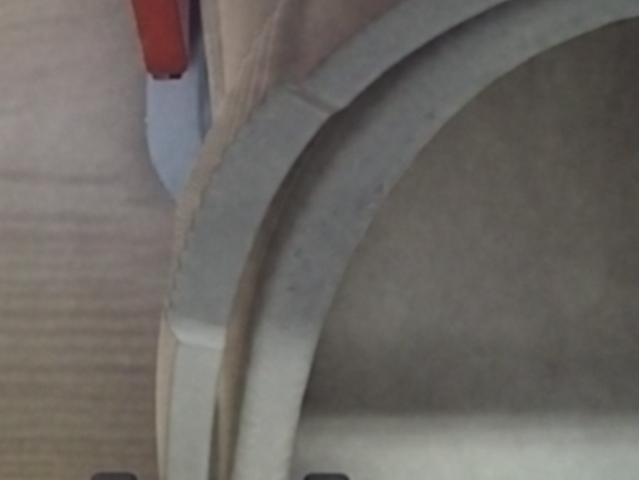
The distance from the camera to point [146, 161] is 21.5 cm.
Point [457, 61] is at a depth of 9.9 cm.
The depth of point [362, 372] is 16.2 cm.
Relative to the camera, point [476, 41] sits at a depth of 9.8 cm.
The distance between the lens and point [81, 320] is 21.3 cm.
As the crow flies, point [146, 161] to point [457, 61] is 12.4 cm.
